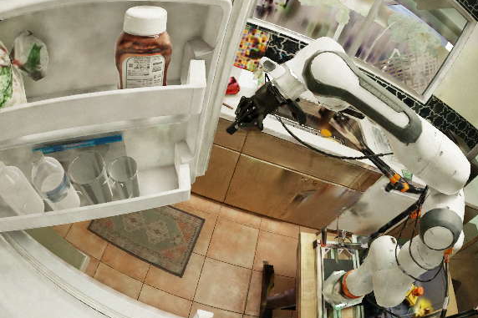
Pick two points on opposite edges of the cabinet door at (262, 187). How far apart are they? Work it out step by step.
Real size: about 45.4 cm
Endpoints: (232, 178), (294, 198)
Size in the image = sqrt((294 - 232)^2 + (198 - 178)^2) = 65 px
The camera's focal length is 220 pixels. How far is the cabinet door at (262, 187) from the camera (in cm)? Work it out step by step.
Depth = focal length * real size / size in the image = 220 * 45.4 / 65 = 153.7 cm
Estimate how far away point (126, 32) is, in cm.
19.7
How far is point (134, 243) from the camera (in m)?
1.27
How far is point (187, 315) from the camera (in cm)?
106.4
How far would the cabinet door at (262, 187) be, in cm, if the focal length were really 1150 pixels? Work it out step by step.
Depth = focal length * real size / size in the image = 1150 * 45.4 / 65 = 803.2 cm
